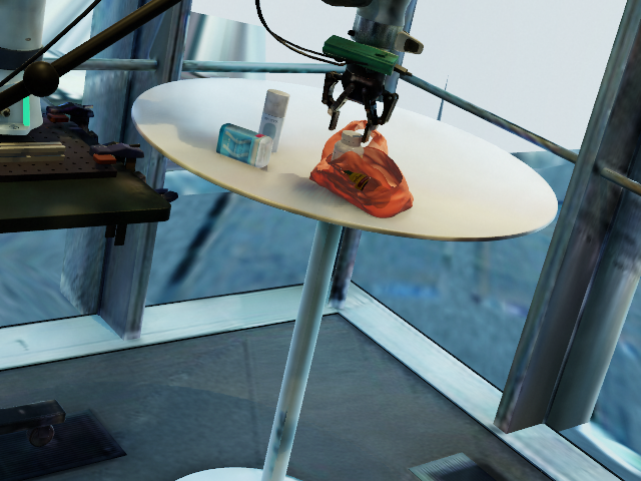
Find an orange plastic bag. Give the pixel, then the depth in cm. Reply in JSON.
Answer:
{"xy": [383, 198], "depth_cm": 184.0}

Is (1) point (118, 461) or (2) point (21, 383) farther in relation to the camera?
(2) point (21, 383)

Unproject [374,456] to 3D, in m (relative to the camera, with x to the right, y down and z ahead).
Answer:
(0.158, 0.635, 3.098)

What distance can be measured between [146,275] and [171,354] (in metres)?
0.274

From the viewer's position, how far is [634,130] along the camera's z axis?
119.70 inches

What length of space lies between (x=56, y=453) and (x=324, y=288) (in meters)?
0.964

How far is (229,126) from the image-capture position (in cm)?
197.3

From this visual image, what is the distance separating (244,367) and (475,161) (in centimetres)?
135.7

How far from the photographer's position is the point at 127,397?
3.119 m

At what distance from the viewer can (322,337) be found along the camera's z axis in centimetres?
371.3

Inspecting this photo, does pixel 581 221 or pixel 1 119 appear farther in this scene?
pixel 581 221

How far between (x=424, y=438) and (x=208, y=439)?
2.236 feet

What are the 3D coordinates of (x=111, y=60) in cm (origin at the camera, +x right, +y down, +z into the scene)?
(-59.2, -50.9, 298.5)

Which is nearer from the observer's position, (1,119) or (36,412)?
(1,119)

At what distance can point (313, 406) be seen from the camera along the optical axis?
328.4cm

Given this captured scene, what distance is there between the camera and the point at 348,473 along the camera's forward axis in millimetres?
2993

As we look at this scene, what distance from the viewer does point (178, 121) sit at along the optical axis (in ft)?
6.974

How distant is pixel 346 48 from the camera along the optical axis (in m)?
1.817
